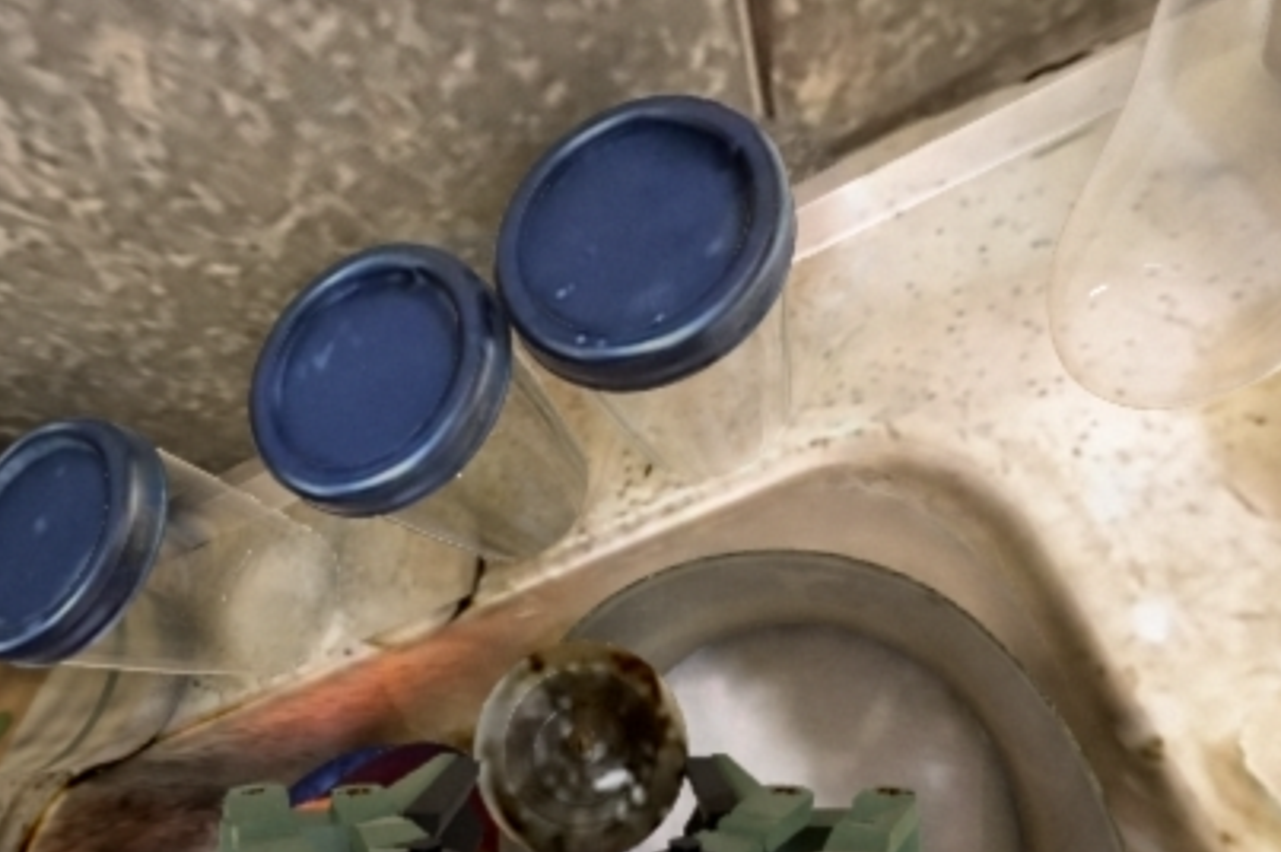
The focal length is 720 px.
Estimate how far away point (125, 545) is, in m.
0.22
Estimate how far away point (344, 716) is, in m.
0.36
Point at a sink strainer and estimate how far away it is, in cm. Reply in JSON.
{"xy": [564, 742], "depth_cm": 19.8}
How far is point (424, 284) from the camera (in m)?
0.21
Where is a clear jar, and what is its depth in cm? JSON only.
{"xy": [214, 615], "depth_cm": 25.4}
